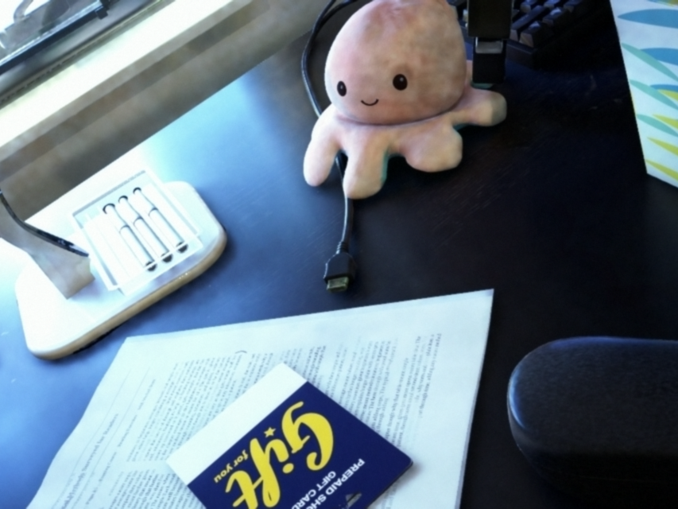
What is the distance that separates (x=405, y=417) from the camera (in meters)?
0.464

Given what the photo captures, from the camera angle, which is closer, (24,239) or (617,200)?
(617,200)

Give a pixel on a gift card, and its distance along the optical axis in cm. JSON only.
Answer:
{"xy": [322, 441], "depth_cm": 47.1}

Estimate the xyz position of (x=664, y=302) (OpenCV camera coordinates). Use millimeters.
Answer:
(176, 26, 457)

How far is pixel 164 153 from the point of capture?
0.879 metres

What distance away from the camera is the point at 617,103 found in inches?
24.56

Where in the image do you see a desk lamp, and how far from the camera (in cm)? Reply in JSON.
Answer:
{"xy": [57, 282], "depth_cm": 68.9}

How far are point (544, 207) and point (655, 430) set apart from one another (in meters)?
0.242

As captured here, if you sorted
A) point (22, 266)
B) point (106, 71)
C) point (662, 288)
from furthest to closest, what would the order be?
1. point (106, 71)
2. point (22, 266)
3. point (662, 288)

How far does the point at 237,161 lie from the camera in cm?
79.8

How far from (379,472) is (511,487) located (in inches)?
2.74

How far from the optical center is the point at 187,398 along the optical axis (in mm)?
550

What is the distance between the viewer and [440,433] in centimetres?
44.5

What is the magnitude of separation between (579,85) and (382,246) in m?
0.212

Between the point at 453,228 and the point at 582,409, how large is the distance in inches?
9.27

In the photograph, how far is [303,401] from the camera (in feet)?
1.647

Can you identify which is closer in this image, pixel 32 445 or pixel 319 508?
pixel 319 508

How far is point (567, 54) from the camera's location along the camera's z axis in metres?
0.710

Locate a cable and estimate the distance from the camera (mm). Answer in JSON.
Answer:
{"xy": [337, 276], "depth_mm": 576}

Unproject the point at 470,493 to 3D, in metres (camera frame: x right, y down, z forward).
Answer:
(0.064, 0.116, 0.412)
